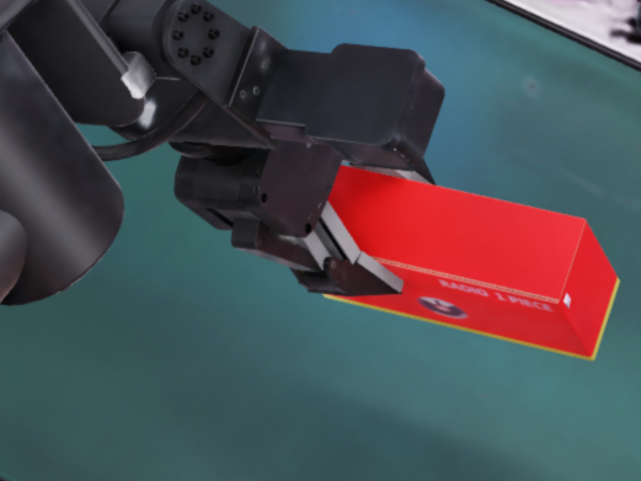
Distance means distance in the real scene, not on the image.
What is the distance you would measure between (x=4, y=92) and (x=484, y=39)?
59.3 centimetres

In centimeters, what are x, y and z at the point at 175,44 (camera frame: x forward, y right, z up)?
(139.5, -6.2, 8.4)

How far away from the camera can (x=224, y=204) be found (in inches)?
58.74

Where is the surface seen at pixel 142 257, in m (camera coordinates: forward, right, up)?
(1.823, -0.100, -0.010)

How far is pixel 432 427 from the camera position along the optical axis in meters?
1.754

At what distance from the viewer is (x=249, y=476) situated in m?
1.744

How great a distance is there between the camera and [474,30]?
6.218ft

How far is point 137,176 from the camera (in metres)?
1.853

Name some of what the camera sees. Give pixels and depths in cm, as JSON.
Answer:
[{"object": "red box", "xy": [439, 244], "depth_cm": 155.4}]

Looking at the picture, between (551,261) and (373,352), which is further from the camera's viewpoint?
(373,352)

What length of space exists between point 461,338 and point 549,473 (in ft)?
0.314

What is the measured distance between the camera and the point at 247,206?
1.482 metres

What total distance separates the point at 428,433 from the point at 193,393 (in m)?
0.130

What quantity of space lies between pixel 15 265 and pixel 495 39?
22.78 inches

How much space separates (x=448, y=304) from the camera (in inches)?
62.59

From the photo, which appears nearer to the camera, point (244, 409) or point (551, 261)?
point (551, 261)

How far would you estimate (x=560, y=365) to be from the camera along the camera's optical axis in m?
1.770
